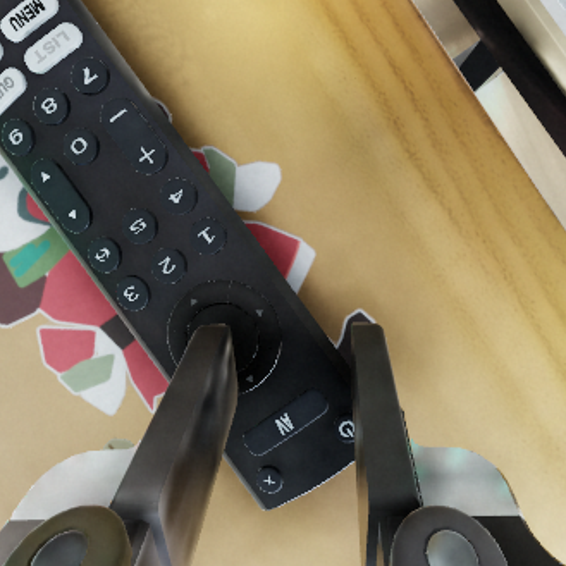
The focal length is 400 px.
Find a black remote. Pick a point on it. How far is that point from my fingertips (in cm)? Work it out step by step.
Where the fingertips would meet: pixel (292, 360), depth ≈ 8.6 cm
Black remote: pixel (114, 217), depth ≈ 9.1 cm
Ahead = object depth - fingertip depth = 9.1 - 8.6 = 0.5 cm
Right of the fingertips ≈ -4.1 cm
Down from the fingertips ≈ -3.1 cm
Distance = √(ahead² + right² + down²) = √(0.5² + (-4.1)² + (-3.1)²) = 5.2 cm
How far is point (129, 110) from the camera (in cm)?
8.8
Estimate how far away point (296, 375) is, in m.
0.09
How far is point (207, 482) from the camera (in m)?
0.07
